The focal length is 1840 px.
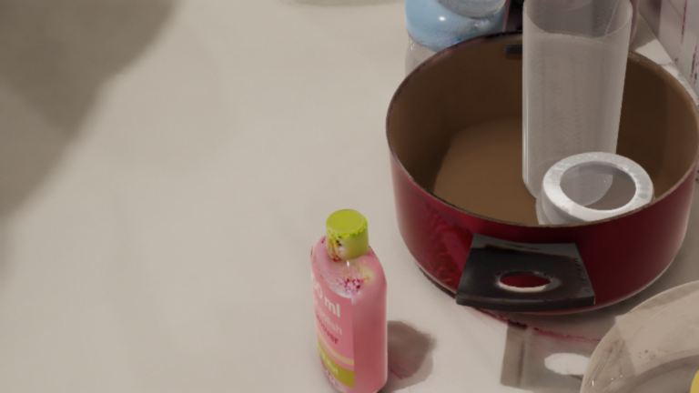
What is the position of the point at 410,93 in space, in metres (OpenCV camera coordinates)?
(0.036, -0.061, 1.087)

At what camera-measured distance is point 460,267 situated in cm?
102.0

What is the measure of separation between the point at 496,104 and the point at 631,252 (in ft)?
0.573

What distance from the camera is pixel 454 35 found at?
111.9 centimetres

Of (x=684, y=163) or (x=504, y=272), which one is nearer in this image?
(x=504, y=272)

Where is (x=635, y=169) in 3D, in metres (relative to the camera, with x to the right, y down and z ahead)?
(0.161, -0.015, 1.034)

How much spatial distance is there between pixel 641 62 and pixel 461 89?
0.362 feet

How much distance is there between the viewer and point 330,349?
0.978 meters

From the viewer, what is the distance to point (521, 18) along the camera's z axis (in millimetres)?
1128

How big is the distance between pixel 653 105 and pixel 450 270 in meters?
0.172

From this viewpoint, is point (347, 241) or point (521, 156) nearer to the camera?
point (347, 241)

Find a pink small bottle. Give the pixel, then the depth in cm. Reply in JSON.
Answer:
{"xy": [349, 320], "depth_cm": 95.0}

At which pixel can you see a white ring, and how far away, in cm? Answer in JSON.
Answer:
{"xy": [561, 206], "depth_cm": 101.1}

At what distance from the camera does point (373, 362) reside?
975 mm

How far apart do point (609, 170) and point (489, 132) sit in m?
0.117

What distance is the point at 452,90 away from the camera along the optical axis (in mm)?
1120

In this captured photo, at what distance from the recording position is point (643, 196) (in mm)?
1017

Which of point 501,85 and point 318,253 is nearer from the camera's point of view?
point 318,253

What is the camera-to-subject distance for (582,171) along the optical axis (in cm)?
105.7
